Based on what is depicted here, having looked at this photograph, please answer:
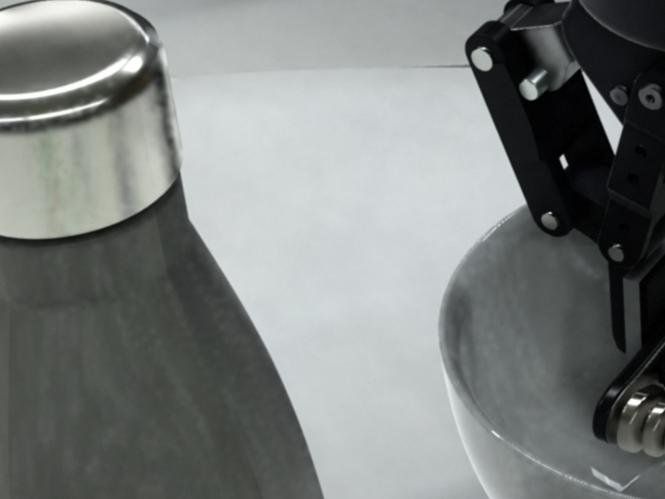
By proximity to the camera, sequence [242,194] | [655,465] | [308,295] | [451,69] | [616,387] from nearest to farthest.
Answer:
[616,387], [655,465], [308,295], [242,194], [451,69]

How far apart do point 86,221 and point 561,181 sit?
226mm

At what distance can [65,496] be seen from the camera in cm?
34.3

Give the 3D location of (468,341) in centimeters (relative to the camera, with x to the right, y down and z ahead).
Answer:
(3.6, 2.4, 55.0)

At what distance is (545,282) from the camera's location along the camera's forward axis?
586 mm

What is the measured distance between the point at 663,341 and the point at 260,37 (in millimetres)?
350

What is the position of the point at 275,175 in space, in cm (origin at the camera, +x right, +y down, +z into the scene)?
(-2.1, -2.7, 75.7)

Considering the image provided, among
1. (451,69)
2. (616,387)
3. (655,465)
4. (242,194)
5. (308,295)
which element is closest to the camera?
(616,387)

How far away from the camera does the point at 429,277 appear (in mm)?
696

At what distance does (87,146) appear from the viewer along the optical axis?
12.41 inches

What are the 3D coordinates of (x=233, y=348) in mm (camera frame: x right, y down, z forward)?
(-17, 17, 350)

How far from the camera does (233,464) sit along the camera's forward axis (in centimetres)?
35.0

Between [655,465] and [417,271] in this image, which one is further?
[417,271]

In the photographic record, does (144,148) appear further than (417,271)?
No

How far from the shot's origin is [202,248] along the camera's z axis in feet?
1.147

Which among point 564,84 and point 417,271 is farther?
point 417,271

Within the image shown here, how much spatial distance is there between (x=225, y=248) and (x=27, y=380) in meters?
0.385

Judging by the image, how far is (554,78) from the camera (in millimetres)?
513

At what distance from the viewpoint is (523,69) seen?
51.5 centimetres

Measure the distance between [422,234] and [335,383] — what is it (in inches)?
3.31

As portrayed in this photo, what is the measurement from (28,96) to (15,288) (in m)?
0.036

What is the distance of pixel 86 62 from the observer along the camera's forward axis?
31.9 centimetres

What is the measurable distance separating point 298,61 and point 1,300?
19.76 inches
